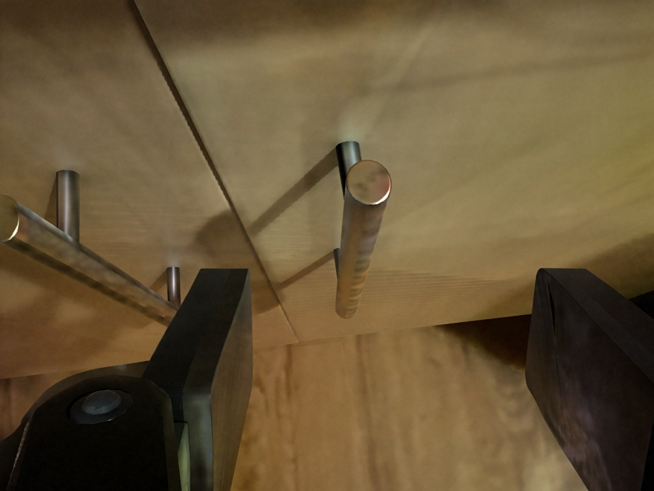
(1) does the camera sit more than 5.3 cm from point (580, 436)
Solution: yes
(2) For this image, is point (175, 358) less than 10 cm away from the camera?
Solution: yes
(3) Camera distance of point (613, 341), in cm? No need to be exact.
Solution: Somewhere near 7 cm.
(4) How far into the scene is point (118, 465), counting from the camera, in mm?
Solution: About 42 mm.
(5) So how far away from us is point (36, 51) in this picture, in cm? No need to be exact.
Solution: Maybe 12 cm.
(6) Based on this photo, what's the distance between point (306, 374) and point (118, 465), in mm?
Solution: They're about 782 mm apart.
